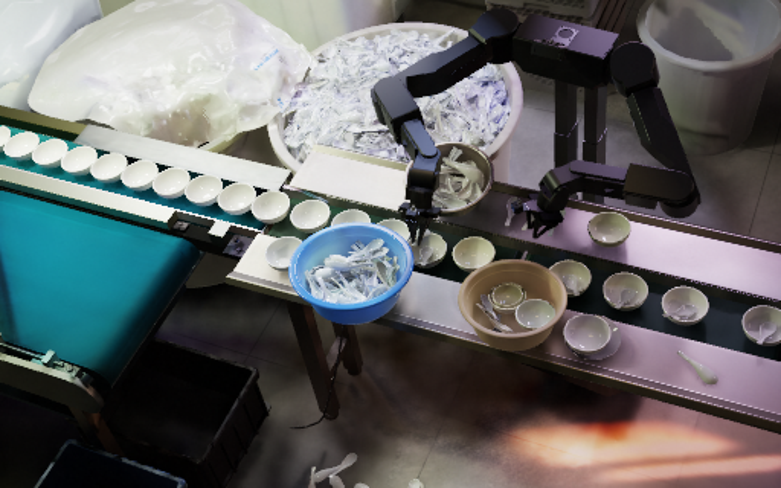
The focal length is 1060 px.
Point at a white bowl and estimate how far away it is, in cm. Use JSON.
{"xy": [278, 202], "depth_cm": 321.9}
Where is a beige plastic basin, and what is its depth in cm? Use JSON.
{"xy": [485, 281], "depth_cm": 280.7}
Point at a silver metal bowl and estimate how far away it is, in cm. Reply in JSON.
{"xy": [461, 154], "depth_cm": 312.1}
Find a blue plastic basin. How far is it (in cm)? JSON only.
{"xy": [366, 234], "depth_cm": 293.6}
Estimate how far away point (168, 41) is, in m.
3.812
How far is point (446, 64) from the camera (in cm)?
289.2
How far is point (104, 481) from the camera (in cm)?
335.1
